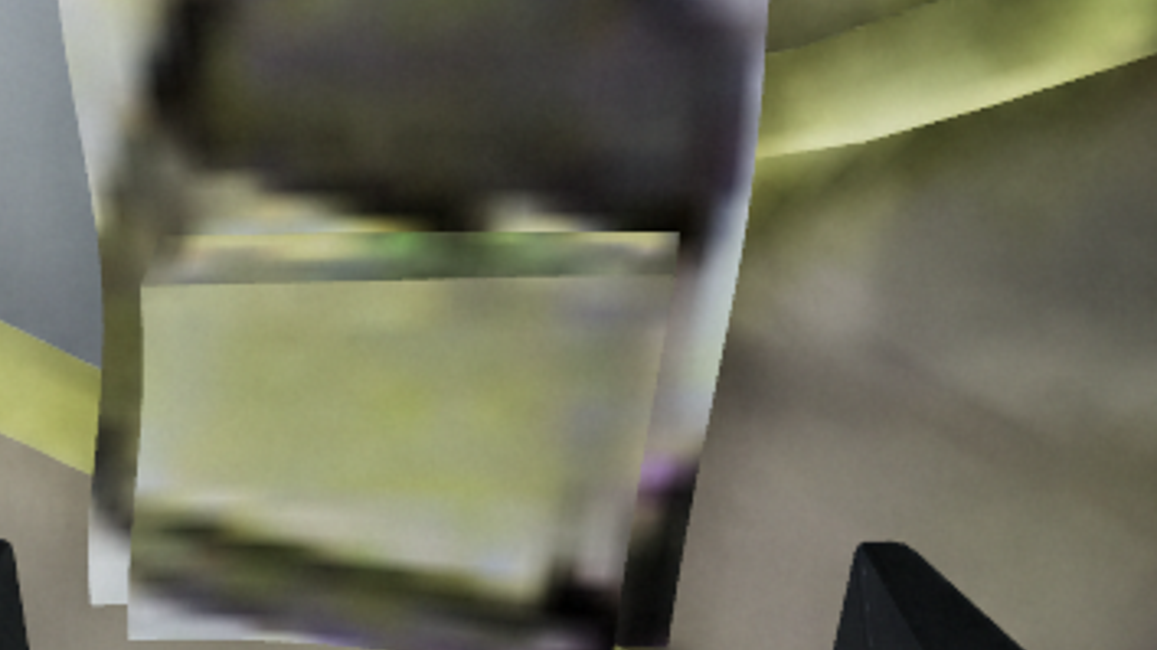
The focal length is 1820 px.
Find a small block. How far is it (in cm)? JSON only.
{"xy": [508, 96], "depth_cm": 11.2}
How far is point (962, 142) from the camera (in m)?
0.114
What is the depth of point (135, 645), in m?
0.145
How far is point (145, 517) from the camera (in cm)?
12.7
